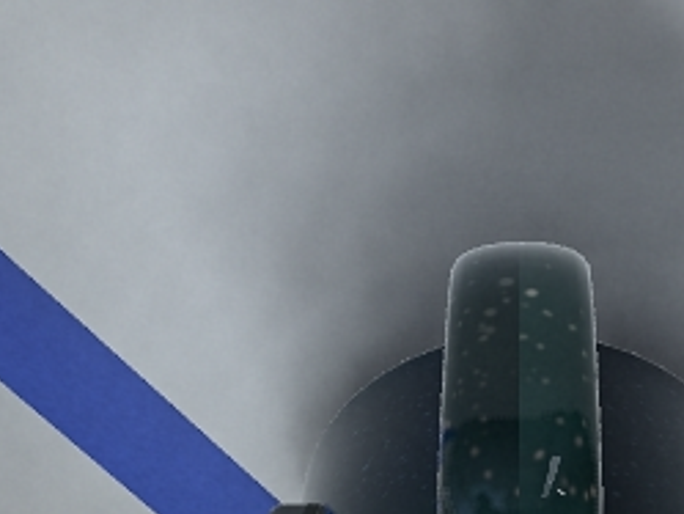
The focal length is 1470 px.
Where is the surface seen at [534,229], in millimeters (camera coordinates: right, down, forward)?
(36, -5, 277)

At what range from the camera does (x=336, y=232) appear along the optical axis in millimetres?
282

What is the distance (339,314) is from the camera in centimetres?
29.1

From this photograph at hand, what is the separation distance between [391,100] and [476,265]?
0.04 metres

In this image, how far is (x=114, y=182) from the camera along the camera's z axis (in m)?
0.28

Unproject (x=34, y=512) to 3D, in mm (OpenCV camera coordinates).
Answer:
(-66, 55, 327)

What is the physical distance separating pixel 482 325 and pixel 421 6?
6.1cm

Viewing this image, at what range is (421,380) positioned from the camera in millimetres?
282

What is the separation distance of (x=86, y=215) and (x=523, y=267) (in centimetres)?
8.9

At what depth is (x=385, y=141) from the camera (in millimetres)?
270

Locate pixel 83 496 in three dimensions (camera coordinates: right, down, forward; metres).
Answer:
(-0.055, 0.051, 0.323)

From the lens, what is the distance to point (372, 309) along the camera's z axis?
29.0cm

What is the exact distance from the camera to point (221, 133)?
0.27 metres

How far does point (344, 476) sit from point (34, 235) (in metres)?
0.07

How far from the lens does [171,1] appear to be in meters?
0.26

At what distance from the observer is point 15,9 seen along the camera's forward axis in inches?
10.44

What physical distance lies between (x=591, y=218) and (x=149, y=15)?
0.09m
